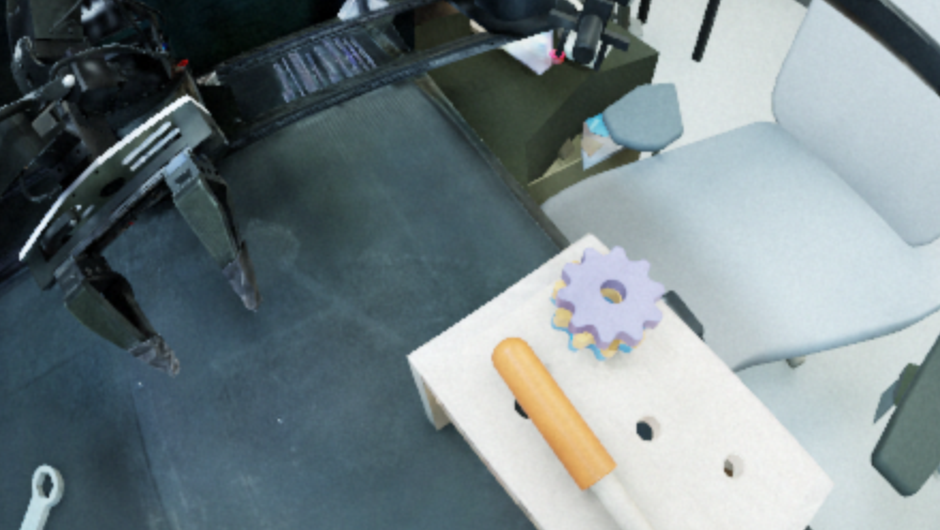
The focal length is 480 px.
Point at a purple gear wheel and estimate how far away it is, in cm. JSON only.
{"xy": [620, 328], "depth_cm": 20.7}
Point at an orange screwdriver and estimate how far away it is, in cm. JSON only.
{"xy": [571, 428], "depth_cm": 18.9}
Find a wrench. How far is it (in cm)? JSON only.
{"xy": [35, 511], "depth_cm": 25.1}
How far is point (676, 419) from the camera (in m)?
0.205
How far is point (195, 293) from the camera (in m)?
0.399
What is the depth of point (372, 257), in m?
0.420
